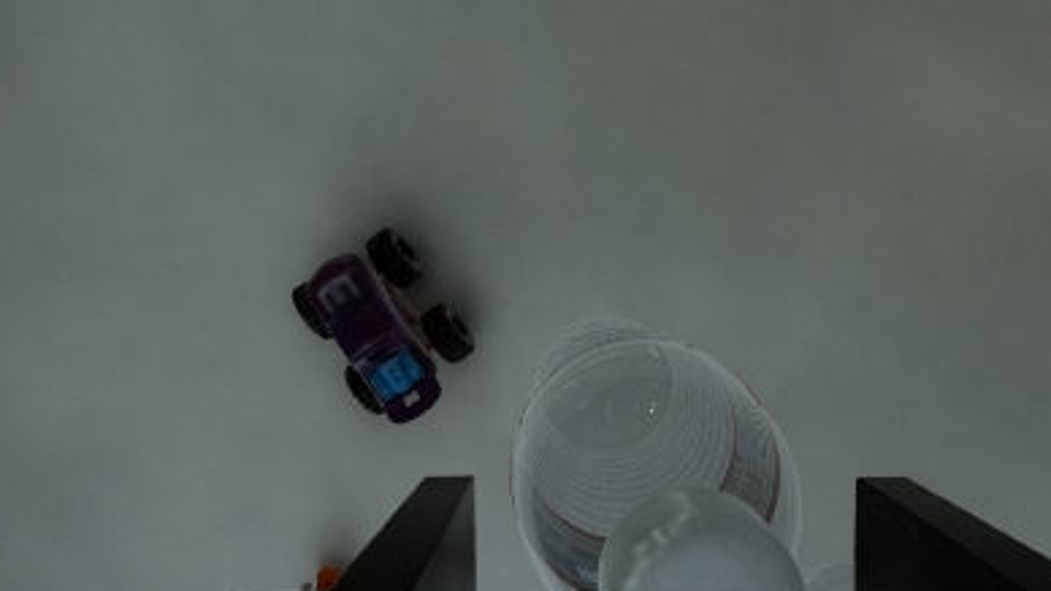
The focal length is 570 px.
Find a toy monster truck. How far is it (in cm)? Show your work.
Position in the image: (339, 304)
Opposite edges: (338, 255), (437, 400)
Size in pixels = √((437 − 338)² + (400 − 255)²) = 176 px
True size ≈ 7.2 cm
Depth = focal length × true size / size in pixels = 570 × 7.2 / 176 = 23.3 cm
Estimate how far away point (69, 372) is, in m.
0.270
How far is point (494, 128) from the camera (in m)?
0.269
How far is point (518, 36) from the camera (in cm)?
26.8
